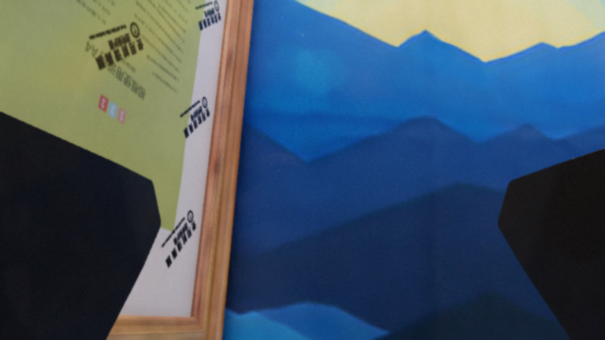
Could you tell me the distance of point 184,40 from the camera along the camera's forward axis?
0.942 ft

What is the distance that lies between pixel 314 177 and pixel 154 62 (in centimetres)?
14.8

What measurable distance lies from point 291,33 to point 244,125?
0.311 feet

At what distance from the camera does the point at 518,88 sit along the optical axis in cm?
37.7

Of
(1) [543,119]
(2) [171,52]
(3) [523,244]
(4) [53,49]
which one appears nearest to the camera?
(3) [523,244]

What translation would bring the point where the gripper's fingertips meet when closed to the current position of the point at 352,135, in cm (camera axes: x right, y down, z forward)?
(3.4, -3.4, 26.3)

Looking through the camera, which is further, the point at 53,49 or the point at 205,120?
the point at 205,120

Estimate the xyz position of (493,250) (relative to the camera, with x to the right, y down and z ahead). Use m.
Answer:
(0.142, 0.060, 0.333)

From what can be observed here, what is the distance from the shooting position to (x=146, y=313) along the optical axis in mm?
236

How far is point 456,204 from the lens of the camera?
34.3cm

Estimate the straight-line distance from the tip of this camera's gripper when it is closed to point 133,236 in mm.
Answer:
39

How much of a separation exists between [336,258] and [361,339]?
58 mm

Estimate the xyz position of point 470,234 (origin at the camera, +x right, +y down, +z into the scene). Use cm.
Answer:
(12.6, 4.8, 33.6)

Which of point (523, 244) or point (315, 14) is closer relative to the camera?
point (523, 244)

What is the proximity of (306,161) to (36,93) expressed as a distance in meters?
0.207

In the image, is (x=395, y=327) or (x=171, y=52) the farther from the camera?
(x=395, y=327)

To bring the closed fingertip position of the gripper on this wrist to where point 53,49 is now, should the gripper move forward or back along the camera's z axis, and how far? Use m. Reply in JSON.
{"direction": "forward", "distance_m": 0.086}

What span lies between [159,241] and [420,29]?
0.282 m

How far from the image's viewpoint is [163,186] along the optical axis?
0.842ft

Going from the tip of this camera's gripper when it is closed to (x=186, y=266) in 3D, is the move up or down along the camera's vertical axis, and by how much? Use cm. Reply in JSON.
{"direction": "down", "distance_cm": 5.3}

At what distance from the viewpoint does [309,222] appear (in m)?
0.336

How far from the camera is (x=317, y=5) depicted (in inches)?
15.61

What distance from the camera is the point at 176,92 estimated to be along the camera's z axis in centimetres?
27.4

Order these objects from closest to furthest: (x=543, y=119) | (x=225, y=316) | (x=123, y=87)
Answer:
(x=123, y=87), (x=225, y=316), (x=543, y=119)

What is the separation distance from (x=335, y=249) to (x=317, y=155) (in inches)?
2.94

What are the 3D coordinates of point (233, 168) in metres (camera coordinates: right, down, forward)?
(-0.051, -0.001, 0.332)

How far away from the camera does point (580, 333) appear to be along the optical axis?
0.070 metres
